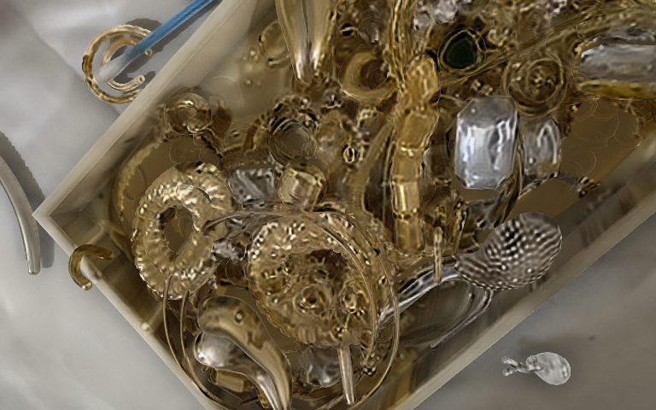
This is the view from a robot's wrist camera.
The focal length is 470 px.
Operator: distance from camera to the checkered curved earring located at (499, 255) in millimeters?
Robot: 126
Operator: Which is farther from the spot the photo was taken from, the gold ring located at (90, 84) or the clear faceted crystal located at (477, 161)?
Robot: gold ring
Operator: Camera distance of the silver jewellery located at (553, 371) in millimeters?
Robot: 138
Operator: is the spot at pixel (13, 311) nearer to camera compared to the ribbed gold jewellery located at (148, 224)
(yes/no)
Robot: No.
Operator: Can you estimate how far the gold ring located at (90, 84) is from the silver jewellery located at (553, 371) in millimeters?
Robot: 172
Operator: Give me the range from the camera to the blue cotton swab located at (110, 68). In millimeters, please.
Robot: 153
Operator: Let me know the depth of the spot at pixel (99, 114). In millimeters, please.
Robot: 165
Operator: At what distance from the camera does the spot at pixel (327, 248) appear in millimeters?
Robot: 142
